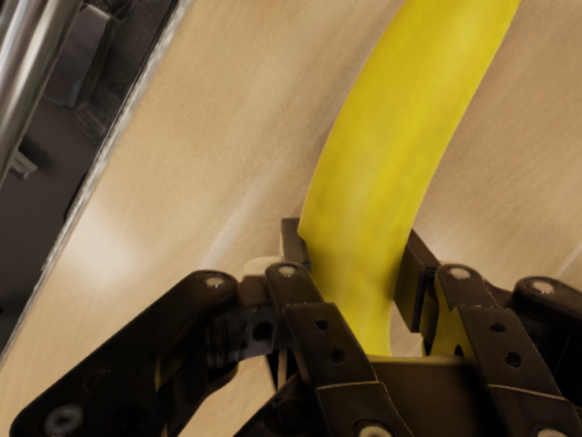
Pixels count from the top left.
| lens-to-spot at x=331, y=264 distance | 13.5 cm |
| the spot at x=254, y=319 observed depth | 11.1 cm |
| the spot at x=54, y=309 z-depth | 19.6 cm |
| the spot at x=428, y=55 distance from the spot at x=331, y=264 | 6.2 cm |
| distance camera to the spot at x=349, y=66 | 16.8 cm |
